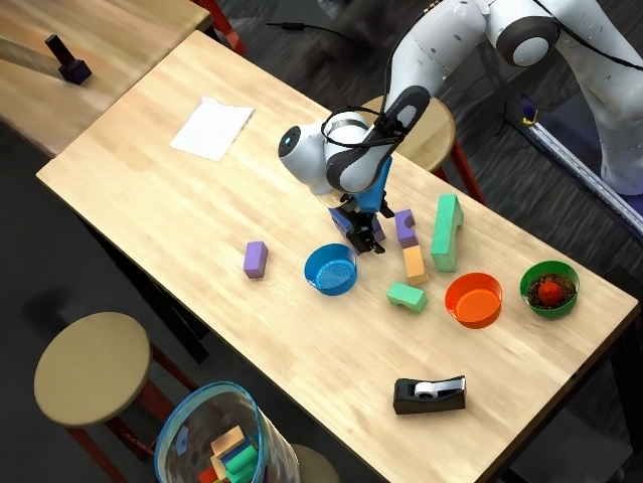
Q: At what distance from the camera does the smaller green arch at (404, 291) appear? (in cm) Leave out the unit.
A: 248
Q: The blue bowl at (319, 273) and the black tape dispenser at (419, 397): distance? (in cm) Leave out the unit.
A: 44
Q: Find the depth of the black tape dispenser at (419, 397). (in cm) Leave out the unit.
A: 230
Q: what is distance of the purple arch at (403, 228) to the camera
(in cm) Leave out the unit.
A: 257
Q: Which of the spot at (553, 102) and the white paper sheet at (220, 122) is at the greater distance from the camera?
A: spot at (553, 102)
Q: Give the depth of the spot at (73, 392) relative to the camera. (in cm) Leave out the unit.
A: 306
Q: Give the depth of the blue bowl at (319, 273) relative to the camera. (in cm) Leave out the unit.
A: 262
